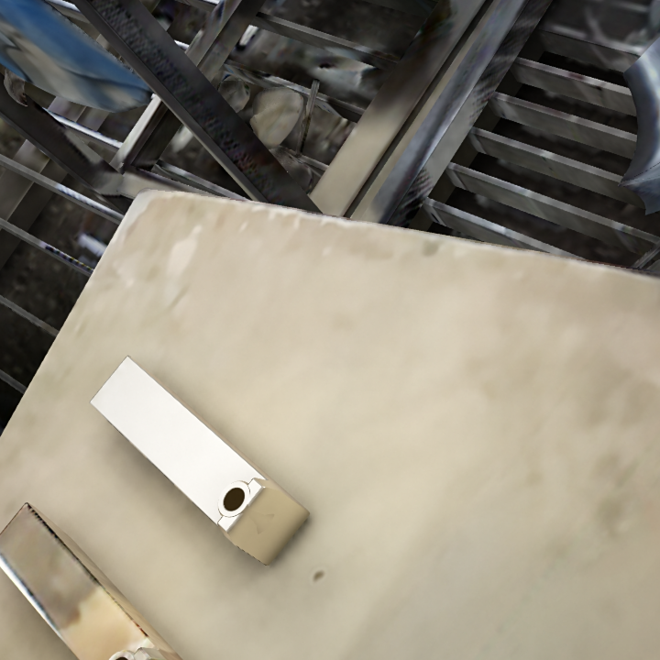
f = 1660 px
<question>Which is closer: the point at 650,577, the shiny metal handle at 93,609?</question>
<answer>point at 650,577</answer>
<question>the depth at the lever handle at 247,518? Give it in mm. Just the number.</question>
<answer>629</answer>
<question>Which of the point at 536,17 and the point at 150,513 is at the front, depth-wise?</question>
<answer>point at 150,513</answer>
